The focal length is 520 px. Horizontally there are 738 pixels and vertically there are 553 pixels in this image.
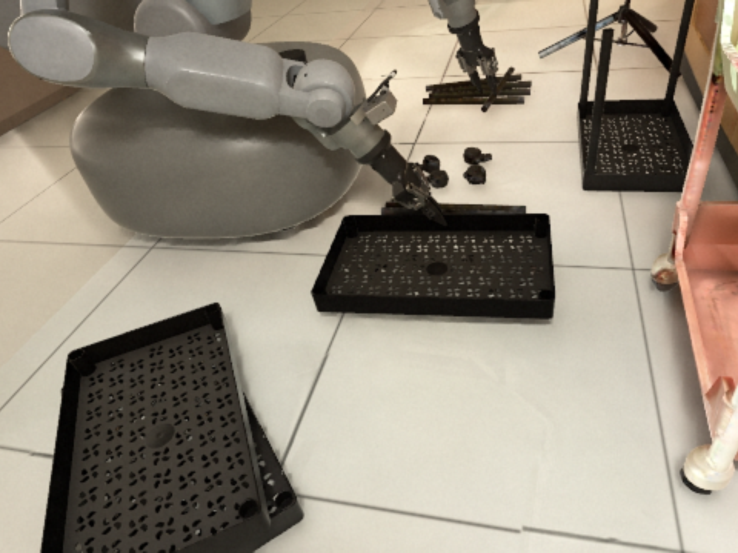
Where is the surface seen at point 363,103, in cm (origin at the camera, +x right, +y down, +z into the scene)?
(-0.7, -26.5, 80.3)

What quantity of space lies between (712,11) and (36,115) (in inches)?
79.99

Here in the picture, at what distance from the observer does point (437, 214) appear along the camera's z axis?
89.8 centimetres

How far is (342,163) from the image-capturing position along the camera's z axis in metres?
1.012

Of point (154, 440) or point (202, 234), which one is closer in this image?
point (154, 440)

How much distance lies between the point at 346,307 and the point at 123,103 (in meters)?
0.606

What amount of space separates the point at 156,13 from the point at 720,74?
0.861 meters

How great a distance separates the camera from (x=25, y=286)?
3.475 ft

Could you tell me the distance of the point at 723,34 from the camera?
1.657 feet

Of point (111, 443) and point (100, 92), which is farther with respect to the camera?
point (100, 92)

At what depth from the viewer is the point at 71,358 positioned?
770 millimetres

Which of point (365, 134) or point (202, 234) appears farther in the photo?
point (202, 234)

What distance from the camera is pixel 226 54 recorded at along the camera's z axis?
2.480 feet

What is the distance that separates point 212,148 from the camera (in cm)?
89.1

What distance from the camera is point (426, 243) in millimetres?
916

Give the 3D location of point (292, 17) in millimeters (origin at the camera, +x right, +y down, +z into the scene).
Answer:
(-353, -1220, 2493)

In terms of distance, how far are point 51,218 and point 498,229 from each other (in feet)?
3.364

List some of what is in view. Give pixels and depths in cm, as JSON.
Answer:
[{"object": "black pole", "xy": [603, 63], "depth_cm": 86.4}, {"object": "black tray", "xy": [406, 304], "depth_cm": 77.7}]
